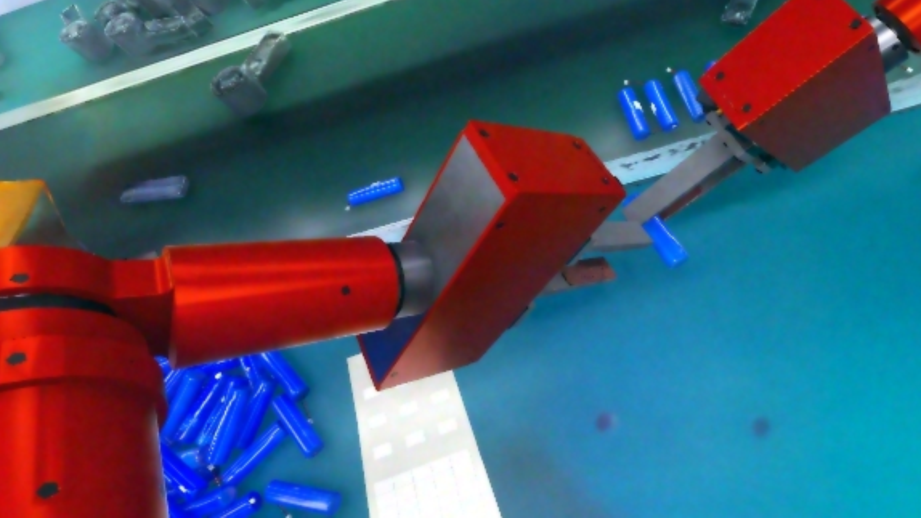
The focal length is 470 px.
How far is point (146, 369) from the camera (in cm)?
13.0
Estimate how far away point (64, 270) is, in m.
0.13
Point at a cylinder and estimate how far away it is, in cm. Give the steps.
Location: (300, 430)
Opposite edges: (277, 395), (317, 455)
Size in the image = √((317 - 277)² + (455 - 395)²) = 72 px
True size ≈ 7.0 cm
Depth = focal length · true size / size in the image = 470 · 7.0 / 72 = 45.7 cm
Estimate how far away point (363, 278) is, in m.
0.19
